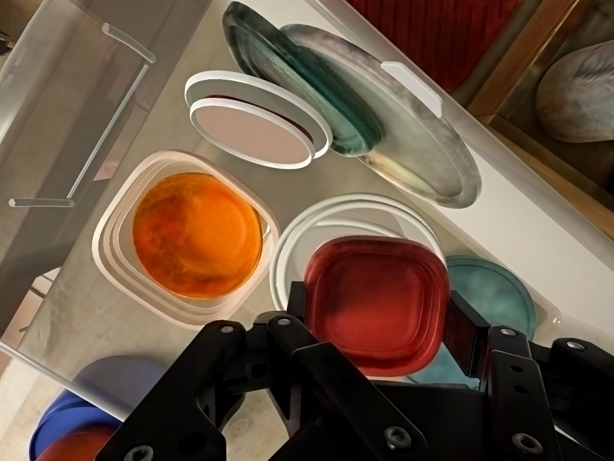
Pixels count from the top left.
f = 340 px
Give the depth of the orange container near (168, 228) relative to the camera. Answer in a sentence.
It's 230 millimeters away.
The round lid near (287, 147) is how far from the orange container near (168, 228)? Tell me briefly.
100 millimeters or so.
Distance of the spot at pixel (598, 47) relative to the spot at pixel (533, 164)? Tell me briefly.
Best guess: 67 millimeters.
does the spot at pixel (0, 414) sit closer to the lens than the round lid near (287, 147) does
Nope.
Which of the spot at pixel (279, 346) and the spot at pixel (382, 241) is at the greater distance from the camera? Tell me briefly.
Looks like the spot at pixel (382, 241).
How far away does the spot at pixel (533, 164) sit from the point where this was shot? Answer in a sentence.
I'd estimate 196 millimeters.
The spot at pixel (430, 115) or the spot at pixel (379, 107), which one's closer? Tell me briefly.
The spot at pixel (430, 115), it seems.
